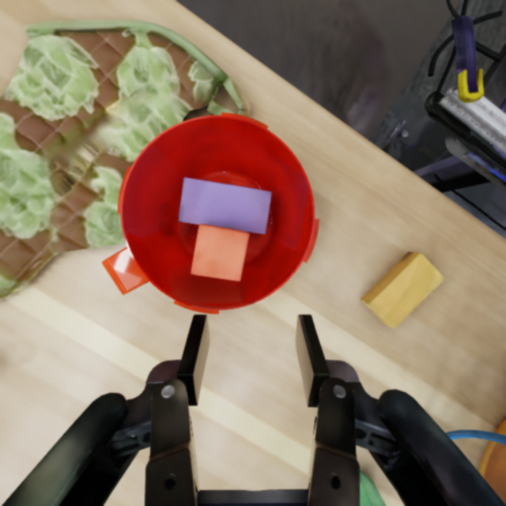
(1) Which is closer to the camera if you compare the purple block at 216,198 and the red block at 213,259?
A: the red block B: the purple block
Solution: A
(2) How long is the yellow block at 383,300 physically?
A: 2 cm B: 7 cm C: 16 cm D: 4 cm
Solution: B
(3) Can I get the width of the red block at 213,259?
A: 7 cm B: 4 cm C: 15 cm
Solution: B
